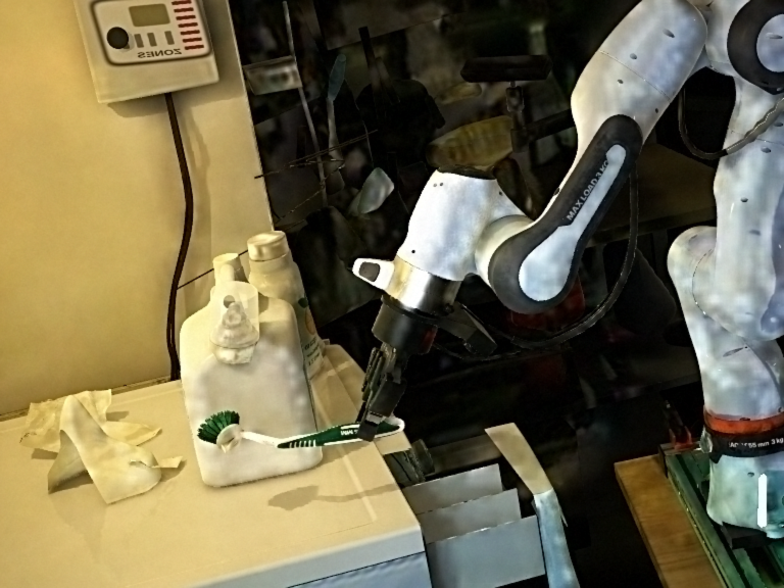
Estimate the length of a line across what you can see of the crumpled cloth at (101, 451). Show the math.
Physical span ≈ 15.9 cm
Opposite edges: (67, 396), (129, 496)
Span in pixels = sqrt((129 - 67)^2 + (496 - 396)^2) = 118 px
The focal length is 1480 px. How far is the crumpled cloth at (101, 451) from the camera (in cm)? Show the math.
Depth = focal length * physical span / span in pixels = 1480 * 15.9 / 118 = 199.4 cm
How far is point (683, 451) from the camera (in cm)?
224.5
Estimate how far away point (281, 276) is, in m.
2.225
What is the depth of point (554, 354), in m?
2.909
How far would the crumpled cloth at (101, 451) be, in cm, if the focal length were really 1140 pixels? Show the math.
Depth = focal length * physical span / span in pixels = 1140 * 15.9 / 118 = 153.6 cm
